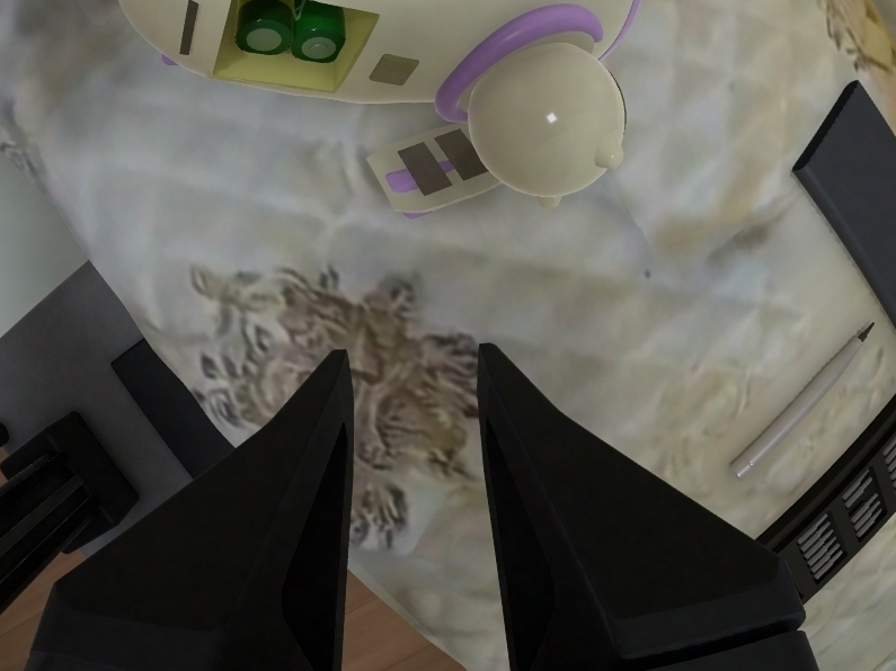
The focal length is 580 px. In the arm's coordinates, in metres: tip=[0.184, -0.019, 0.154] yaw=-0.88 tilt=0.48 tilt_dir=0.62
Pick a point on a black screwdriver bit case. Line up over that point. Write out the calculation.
Black screwdriver bit case: at (805, 512)
Going straight down, the gripper lands at: (403, 302)
Gap right in the image ≈ 0.187 m
Gap up in the image ≈ -0.114 m
Image right, in the arm's axes = (cos(yaw), sin(yaw)) = (cos(-0.88), sin(-0.88)) = (0.637, -0.771)
Image up, in the arm's axes = (-sin(yaw), cos(yaw)) = (0.771, 0.637)
Move = gap right × image right + gap up × image up = 0.187 × (0.637, -0.771) + (-0.114) × (0.771, 0.637) = (0.031, -0.217) m
Target = tip + move = (0.184, -0.019) + (0.031, -0.217) = (0.215, -0.236) m
Length of the move = √(0.031² + (-0.217)²) = 0.219 m
Lined up already (within 0.02 m)? 0.219 ≥ 0.02, so no
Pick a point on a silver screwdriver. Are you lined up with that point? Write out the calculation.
Silver screwdriver: at (789, 418)
Going straight down, the gripper lands at: (403, 302)
Gap right in the image ≈ 0.168 m
Gap up in the image ≈ -0.062 m
Image right, in the arm's axes = (cos(yaw), sin(yaw)) = (cos(-0.88), sin(-0.88)) = (0.637, -0.771)
Image up, in the arm's axes = (-sin(yaw), cos(yaw)) = (0.771, 0.637)
Move = gap right × image right + gap up × image up = 0.168 × (0.637, -0.771) + (-0.062) × (0.771, 0.637) = (0.059, -0.169) m
Target = tip + move = (0.184, -0.019) + (0.059, -0.169) = (0.243, -0.188) m
Length of the move = √(0.059² + (-0.169)²) = 0.179 m
Lined up (within 0.02 m)? 0.179 ≥ 0.02, so no
